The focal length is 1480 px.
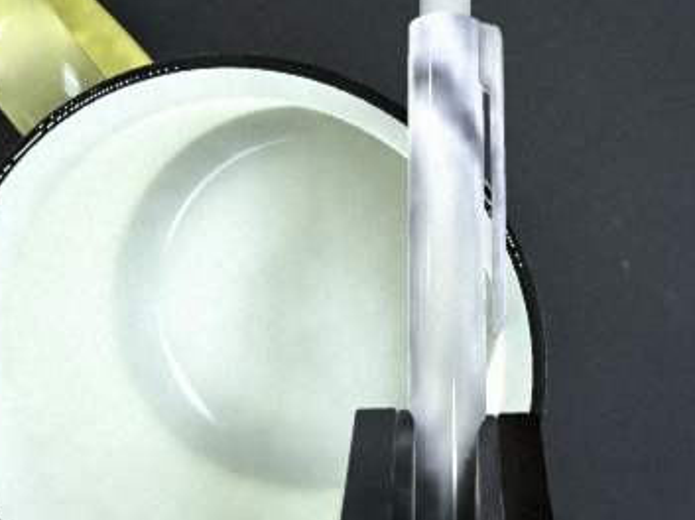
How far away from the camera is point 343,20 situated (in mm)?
305

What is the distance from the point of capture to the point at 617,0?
0.977 ft

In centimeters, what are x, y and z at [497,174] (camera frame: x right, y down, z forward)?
(1.8, -1.0, 17.6)

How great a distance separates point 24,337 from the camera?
25.3 cm

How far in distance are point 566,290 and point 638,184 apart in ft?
0.088

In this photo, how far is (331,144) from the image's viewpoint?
30.2 cm

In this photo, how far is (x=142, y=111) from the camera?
23.2 centimetres

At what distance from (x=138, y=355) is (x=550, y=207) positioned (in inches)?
3.56

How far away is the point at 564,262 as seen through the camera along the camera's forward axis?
30.5 cm

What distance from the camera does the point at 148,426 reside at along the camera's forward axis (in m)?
0.298

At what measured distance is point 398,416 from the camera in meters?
0.169

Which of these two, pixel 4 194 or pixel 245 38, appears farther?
pixel 245 38

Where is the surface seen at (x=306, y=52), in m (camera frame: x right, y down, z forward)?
(-0.009, -0.043, 0.307)

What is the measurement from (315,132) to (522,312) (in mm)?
93

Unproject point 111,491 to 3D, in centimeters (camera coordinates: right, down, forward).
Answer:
(-4.2, 4.1, 26.5)

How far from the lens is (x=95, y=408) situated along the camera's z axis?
0.920 ft

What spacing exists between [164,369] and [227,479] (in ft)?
0.091

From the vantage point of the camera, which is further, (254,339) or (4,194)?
(254,339)

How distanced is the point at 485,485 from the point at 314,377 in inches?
6.15

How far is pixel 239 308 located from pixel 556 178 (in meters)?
0.071
